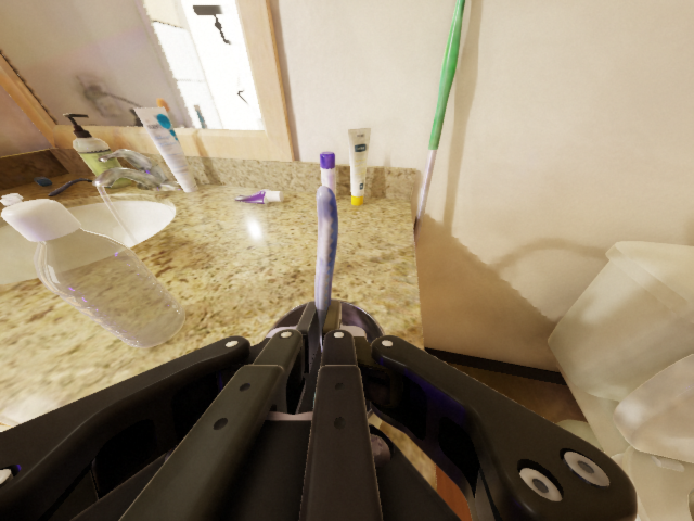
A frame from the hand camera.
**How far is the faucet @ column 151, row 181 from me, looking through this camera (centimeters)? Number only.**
56.1

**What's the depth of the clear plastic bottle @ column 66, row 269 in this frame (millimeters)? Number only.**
157

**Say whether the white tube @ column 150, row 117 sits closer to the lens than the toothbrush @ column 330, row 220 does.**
nope

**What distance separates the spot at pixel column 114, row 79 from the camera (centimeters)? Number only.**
50.4

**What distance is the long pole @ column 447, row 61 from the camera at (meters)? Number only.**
0.339

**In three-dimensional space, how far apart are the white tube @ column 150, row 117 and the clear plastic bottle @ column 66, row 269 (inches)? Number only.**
20.4

